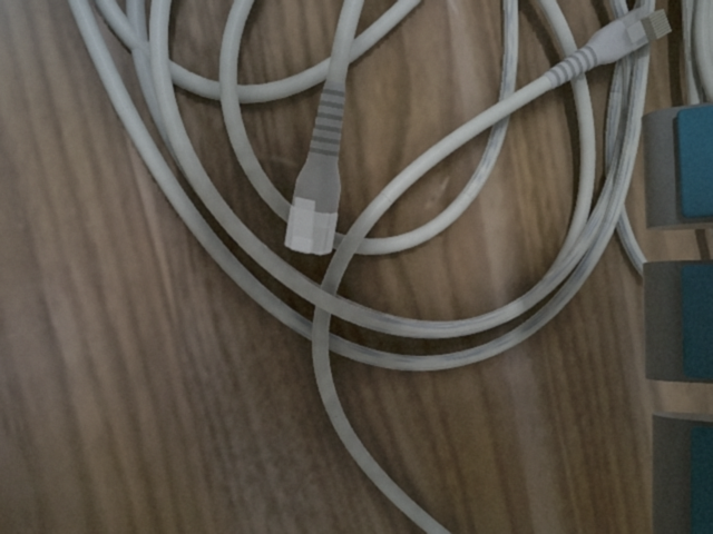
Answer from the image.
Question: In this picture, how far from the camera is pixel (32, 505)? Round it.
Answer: 19 centimeters.

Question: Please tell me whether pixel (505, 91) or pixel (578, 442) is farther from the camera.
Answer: Pixel (578, 442).

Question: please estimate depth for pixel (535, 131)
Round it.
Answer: 24 centimeters.

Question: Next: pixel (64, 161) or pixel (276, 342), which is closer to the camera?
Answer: Pixel (64, 161).

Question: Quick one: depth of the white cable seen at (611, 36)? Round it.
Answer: 23 centimeters.

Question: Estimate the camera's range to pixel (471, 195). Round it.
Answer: 23 centimeters.

